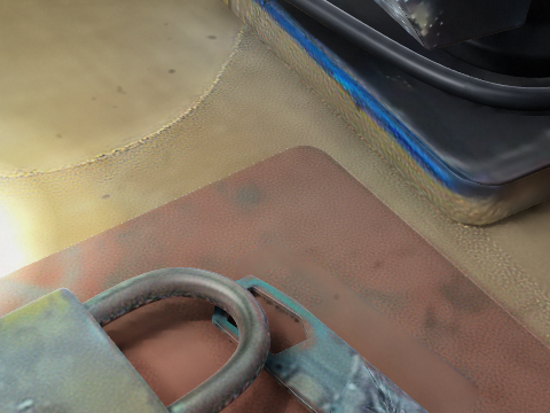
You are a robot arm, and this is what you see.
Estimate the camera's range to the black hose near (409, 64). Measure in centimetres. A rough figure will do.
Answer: around 25 cm
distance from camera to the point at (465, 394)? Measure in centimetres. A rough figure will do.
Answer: around 19 cm
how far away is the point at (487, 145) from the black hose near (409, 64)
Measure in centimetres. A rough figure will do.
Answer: around 3 cm
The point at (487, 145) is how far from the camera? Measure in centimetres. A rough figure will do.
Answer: around 23 cm
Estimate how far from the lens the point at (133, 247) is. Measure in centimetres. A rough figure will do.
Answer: around 22 cm
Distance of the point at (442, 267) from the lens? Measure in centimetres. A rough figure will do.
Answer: around 22 cm
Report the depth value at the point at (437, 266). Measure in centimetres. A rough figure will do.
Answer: around 22 cm
